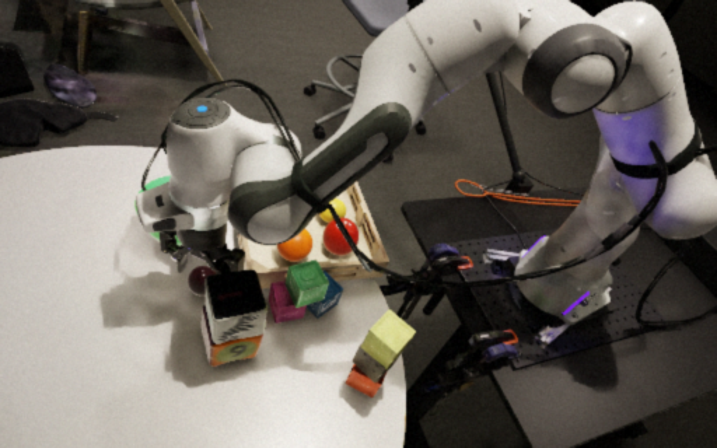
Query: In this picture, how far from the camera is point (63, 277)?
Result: 30.7 inches
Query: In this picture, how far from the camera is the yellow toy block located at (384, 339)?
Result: 26.5 inches
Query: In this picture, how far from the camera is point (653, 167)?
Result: 25.1 inches
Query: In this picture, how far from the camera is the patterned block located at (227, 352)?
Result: 28.2 inches
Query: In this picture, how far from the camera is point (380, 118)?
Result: 20.0 inches
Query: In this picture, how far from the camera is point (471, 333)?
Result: 35.3 inches
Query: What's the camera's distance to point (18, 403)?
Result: 25.2 inches
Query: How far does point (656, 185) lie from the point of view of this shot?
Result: 25.6 inches
